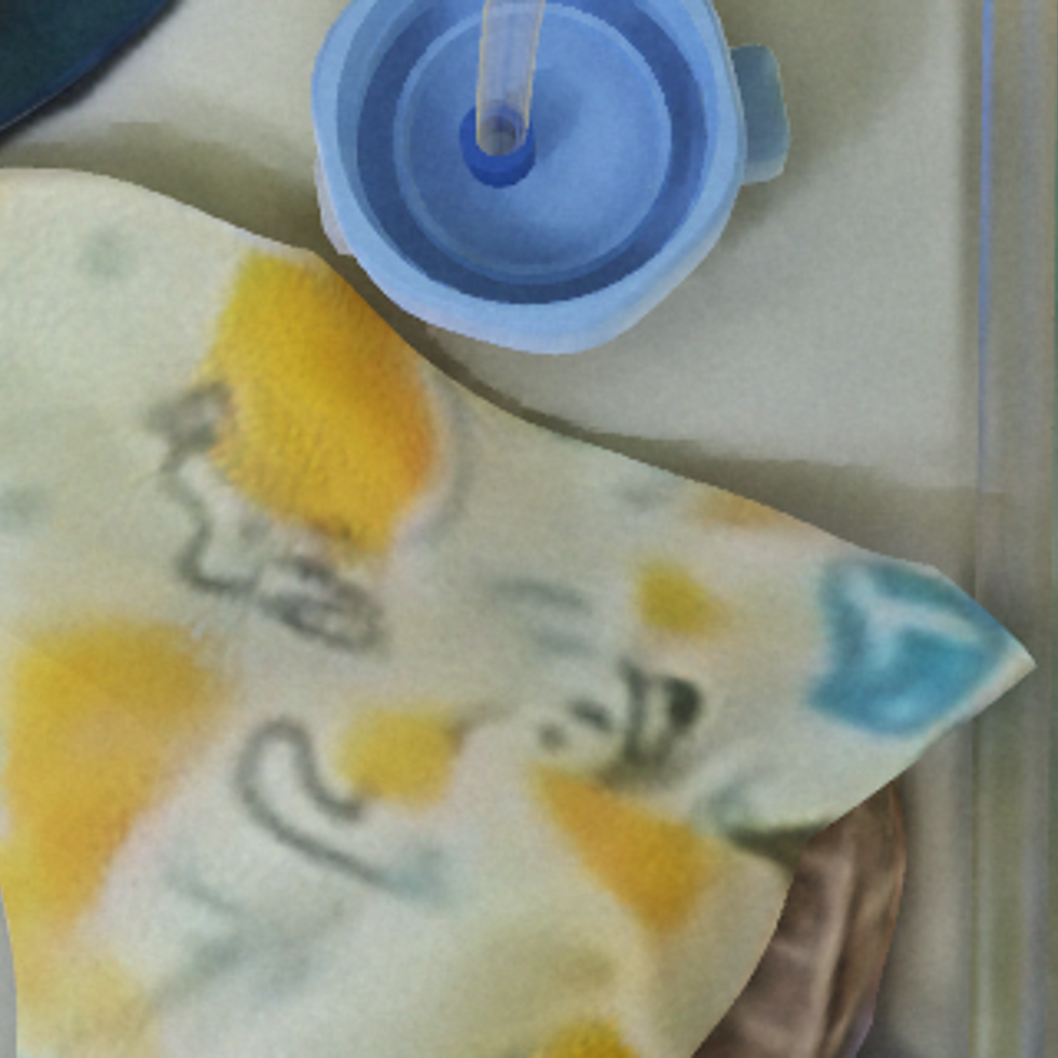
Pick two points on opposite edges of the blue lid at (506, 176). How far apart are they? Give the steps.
Actual size ≈ 7.0 cm
Endpoints: (314, 176), (773, 176)
Size in the image = 773 - 314 = 459 px
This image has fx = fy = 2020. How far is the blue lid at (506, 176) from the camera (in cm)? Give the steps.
Distance = focal length * actual size / size in the image = 2020 * 7.0 / 459 = 30.8 cm
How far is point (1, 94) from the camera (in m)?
0.323
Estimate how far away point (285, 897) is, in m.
0.280
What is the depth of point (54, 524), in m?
0.319
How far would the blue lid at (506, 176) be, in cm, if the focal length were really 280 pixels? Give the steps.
Distance = focal length * actual size / size in the image = 280 * 7.0 / 459 = 4.3 cm
